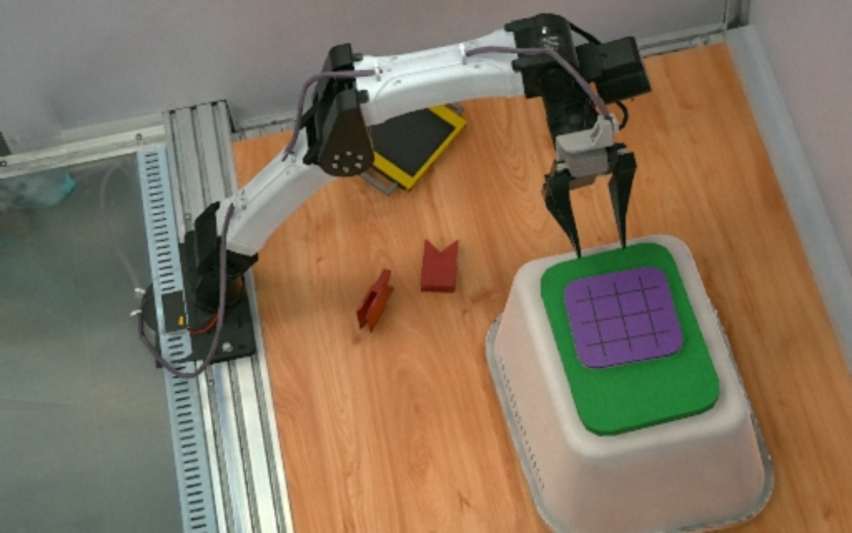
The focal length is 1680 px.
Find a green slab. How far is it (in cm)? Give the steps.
Pixel: (596, 395)
Opposite edges: (561, 360), (695, 318)
Apparent span = √((695 - 561)² + (360 - 318)²) = 140 px
True span ≈ 16.1 cm
Distance from the camera = focal length · true span / apparent span = 1680 · 16.1 / 140 = 193.2 cm
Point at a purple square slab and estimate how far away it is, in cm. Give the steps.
Pixel: (623, 303)
Opposite edges: (570, 327), (675, 308)
Apparent span = √((675 - 570)² + (327 - 308)²) = 107 px
True span ≈ 12.1 cm
Distance from the camera = focal length · true span / apparent span = 1680 · 12.1 / 107 = 190.0 cm
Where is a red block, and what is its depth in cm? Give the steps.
Pixel: (435, 280)
Opposite edges: (422, 264), (457, 267)
Apparent span = √((457 - 422)² + (267 - 264)²) = 35 px
True span ≈ 4.5 cm
Distance from the camera = focal length · true span / apparent span = 1680 · 4.5 / 35 = 216.0 cm
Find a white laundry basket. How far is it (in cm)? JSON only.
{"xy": [644, 470], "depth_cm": 186.8}
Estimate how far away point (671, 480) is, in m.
1.889
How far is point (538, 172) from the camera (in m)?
2.244
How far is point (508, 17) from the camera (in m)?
2.312
